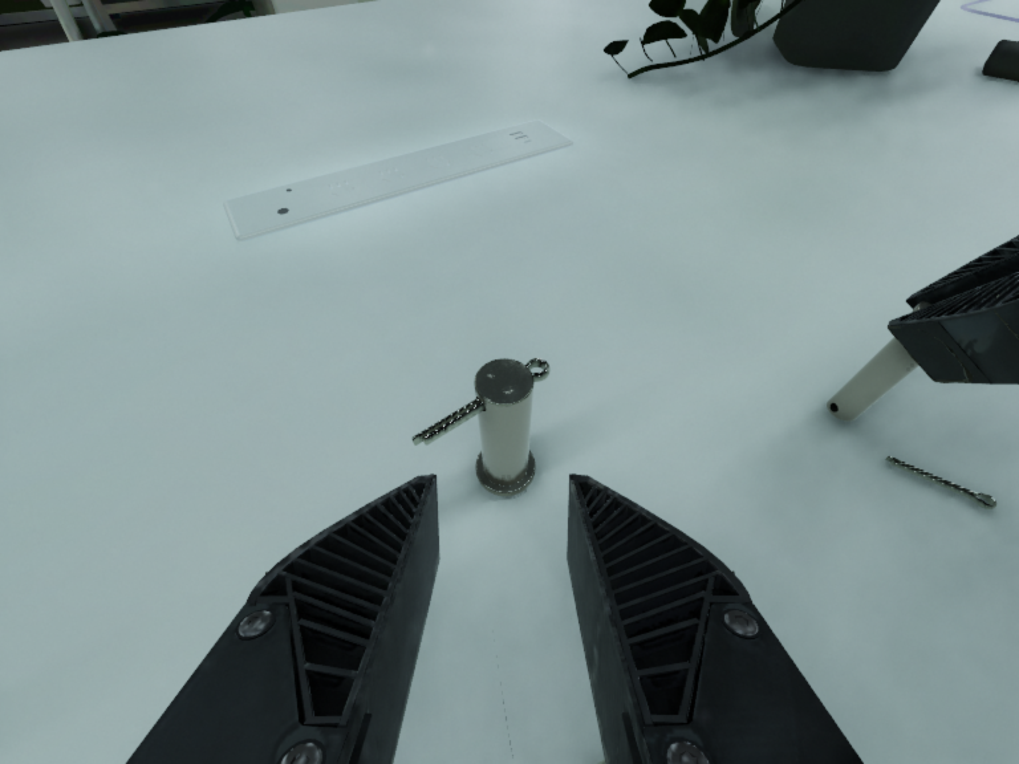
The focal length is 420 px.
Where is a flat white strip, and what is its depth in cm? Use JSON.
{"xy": [267, 214], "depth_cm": 31.1}
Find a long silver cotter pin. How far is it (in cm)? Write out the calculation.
Position in the image: (461, 417)
Opposite edges: (414, 444), (482, 403)
Span in pixels = √((482 − 414)² + (444 − 403)²) = 79 px
Physical span ≈ 2.5 cm
Distance = focal length × physical span ÷ span in pixels = 420 × 2.5 ÷ 79 = 13.3 cm
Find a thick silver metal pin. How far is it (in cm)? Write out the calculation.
Position in the image: (507, 425)
Opposite edges: (479, 427), (530, 426)
Span in pixels = √((530 − 479)² + (427 − 426)²) = 51 px
Physical span ≈ 1.8 cm
Distance = focal length × physical span ÷ span in pixels = 420 × 1.8 ÷ 51 = 14.8 cm
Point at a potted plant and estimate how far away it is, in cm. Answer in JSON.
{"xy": [828, 40], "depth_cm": 49.0}
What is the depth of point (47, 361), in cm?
22.8
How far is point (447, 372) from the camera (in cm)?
22.4
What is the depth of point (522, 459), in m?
0.167
